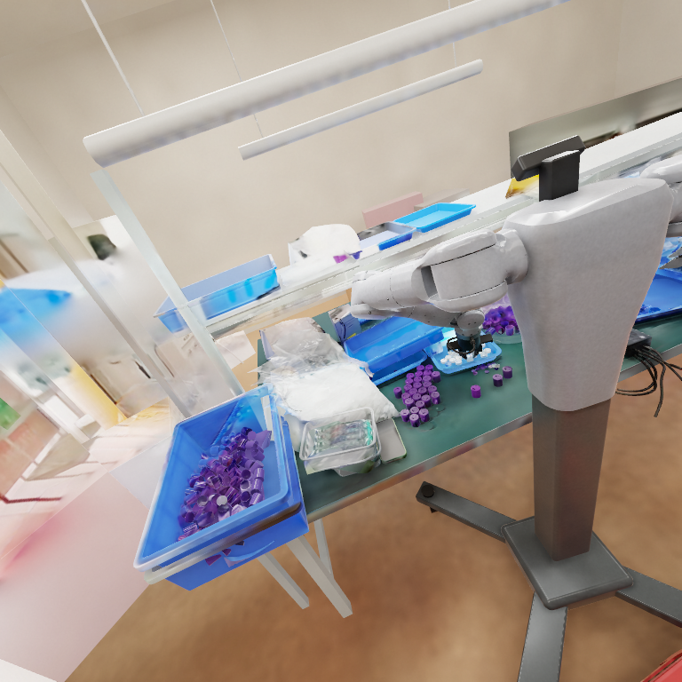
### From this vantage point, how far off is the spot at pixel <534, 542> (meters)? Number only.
1.086

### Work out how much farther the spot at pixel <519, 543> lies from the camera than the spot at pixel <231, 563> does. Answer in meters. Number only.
0.369

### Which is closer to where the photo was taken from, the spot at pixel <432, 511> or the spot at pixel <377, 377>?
spot at pixel <377, 377>

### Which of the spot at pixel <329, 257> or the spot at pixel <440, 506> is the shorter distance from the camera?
spot at pixel <329, 257>

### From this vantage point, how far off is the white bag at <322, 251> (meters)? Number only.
1.078

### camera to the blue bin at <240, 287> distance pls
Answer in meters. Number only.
0.962

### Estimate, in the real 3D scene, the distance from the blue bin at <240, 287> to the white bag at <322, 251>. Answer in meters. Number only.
0.310

